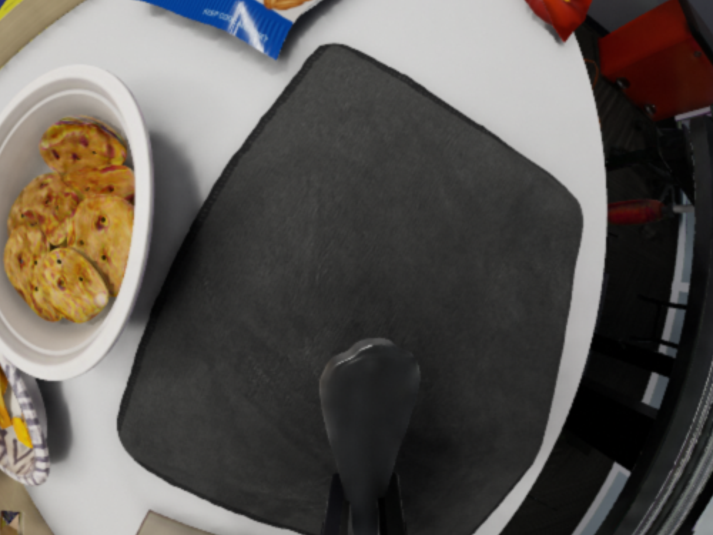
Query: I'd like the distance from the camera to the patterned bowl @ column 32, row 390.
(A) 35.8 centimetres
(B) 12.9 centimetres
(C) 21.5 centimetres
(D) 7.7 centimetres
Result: B
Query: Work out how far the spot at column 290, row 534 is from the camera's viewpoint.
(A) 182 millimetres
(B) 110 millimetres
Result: A
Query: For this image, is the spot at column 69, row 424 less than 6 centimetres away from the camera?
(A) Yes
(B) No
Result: B
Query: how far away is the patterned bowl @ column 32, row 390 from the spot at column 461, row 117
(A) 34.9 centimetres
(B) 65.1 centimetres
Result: A
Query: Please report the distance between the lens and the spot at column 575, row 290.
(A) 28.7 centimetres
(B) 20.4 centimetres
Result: B
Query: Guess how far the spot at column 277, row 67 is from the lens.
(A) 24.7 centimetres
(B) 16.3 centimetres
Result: B
